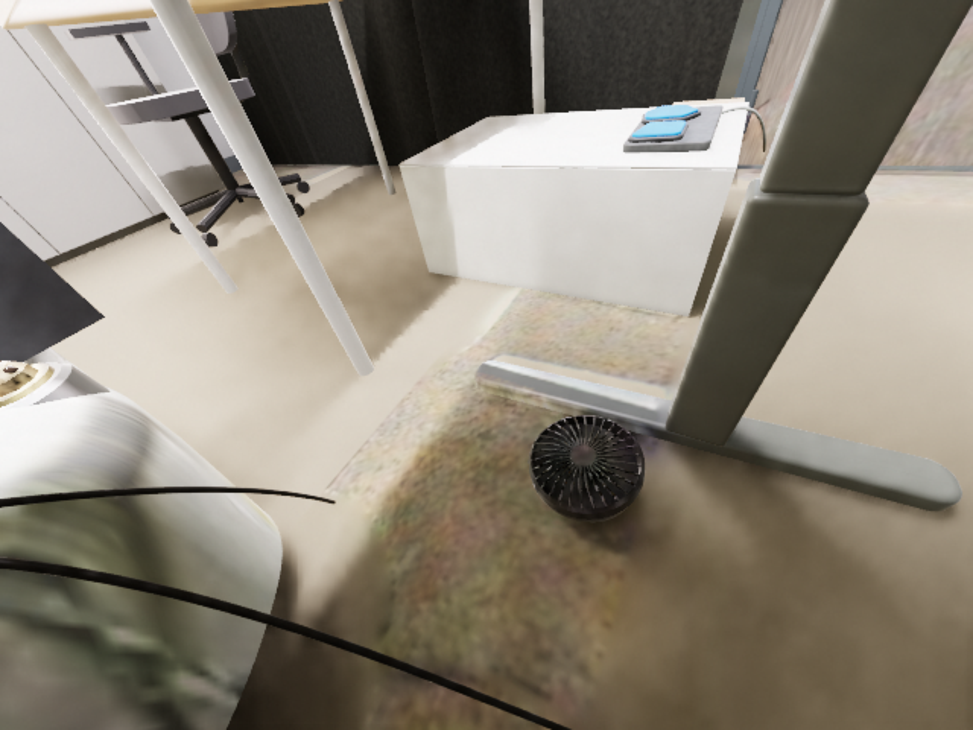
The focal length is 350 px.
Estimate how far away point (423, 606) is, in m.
0.45
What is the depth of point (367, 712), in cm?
38.2
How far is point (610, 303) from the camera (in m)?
0.83
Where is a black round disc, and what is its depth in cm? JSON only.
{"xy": [590, 460], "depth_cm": 48.2}
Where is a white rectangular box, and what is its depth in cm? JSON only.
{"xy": [578, 184], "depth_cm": 68.8}
